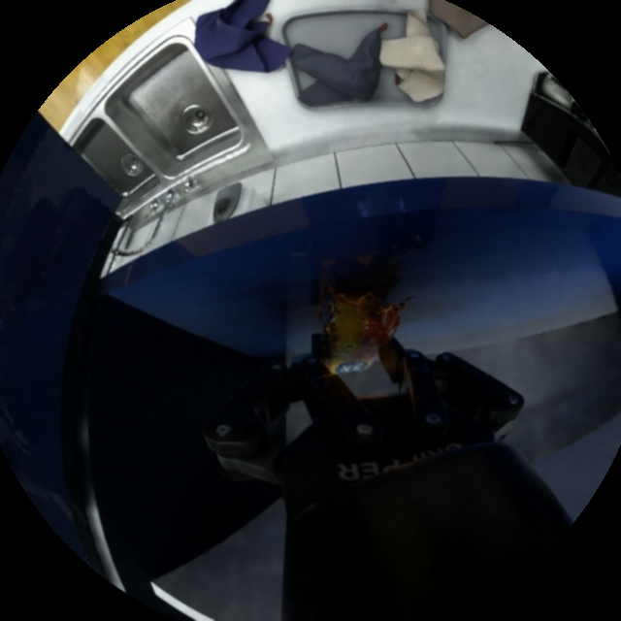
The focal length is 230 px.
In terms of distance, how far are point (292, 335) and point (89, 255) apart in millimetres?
178

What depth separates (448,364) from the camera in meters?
0.11

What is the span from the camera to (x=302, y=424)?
1.201 feet

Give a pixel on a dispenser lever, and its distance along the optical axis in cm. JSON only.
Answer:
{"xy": [222, 212], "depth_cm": 49.0}

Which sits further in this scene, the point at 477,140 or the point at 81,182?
the point at 477,140

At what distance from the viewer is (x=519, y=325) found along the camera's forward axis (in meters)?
0.22

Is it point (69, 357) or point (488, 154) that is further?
point (488, 154)

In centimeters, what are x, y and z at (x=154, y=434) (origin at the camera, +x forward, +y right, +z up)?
(13.5, -12.1, -9.6)

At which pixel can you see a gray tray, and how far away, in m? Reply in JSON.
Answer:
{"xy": [342, 50], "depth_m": 0.307}

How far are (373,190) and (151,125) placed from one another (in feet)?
3.18

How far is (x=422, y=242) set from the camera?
0.09 metres

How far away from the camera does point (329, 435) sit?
0.07m

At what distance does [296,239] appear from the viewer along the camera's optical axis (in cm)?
8.5

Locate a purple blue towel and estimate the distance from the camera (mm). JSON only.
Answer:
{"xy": [262, 52], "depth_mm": 303}

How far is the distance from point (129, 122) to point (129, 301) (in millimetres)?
850

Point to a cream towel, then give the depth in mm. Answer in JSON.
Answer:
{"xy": [423, 76], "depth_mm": 327}

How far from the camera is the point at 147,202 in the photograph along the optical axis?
0.73 meters

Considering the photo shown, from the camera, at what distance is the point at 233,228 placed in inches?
3.60

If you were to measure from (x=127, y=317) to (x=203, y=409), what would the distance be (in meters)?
0.12

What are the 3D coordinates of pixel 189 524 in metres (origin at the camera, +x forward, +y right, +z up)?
(0.128, -0.110, -0.196)

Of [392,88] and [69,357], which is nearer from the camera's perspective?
[69,357]

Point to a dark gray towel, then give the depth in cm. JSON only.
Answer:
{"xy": [350, 77], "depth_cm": 34.2}

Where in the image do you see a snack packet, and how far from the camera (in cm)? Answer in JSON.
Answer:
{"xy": [351, 337], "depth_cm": 12.4}
